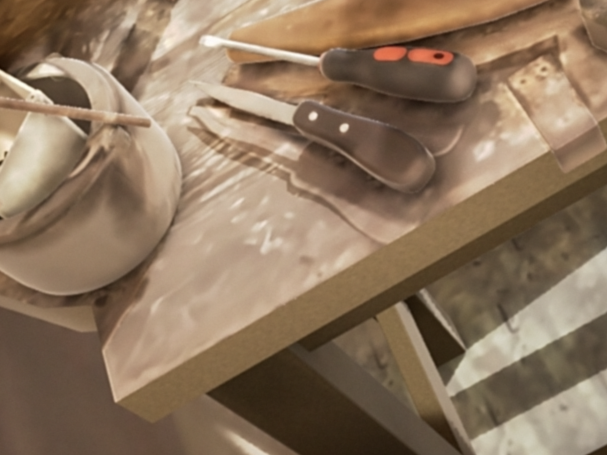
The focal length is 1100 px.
**distance from the spot at pixel (415,185) to the black handled knife at pixel (394,148)? Round it.**
Around 0.03 m.

**How far is the spot at pixel (18,265) from where the picture was taken? Round it.**
Around 0.73 m.

**Estimate depth: the spot at pixel (451,55). Round it.**
Around 0.69 m.

**From the camera, how far is the black handled knife at pixel (394,148)? Round it.**
Around 0.68 m.

